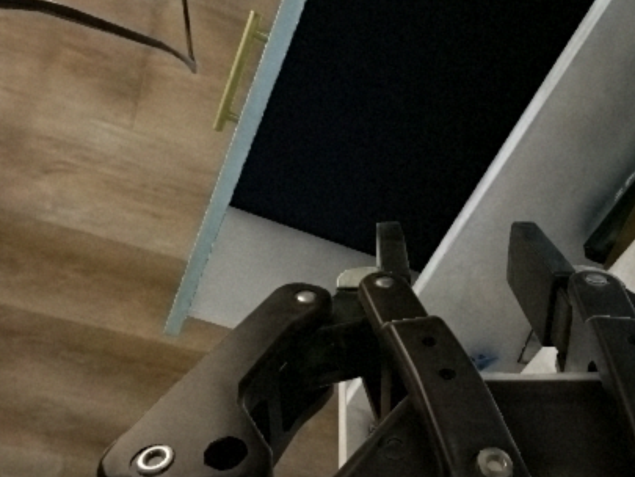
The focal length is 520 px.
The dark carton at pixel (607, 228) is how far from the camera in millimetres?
417 mm.
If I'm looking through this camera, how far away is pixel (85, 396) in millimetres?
1234 mm.
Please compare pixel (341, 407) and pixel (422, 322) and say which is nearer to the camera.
Pixel (422, 322).
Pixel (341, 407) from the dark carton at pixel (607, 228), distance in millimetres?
356 mm.
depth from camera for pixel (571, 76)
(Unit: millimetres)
379 mm.
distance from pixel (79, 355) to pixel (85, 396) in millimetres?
129 mm.
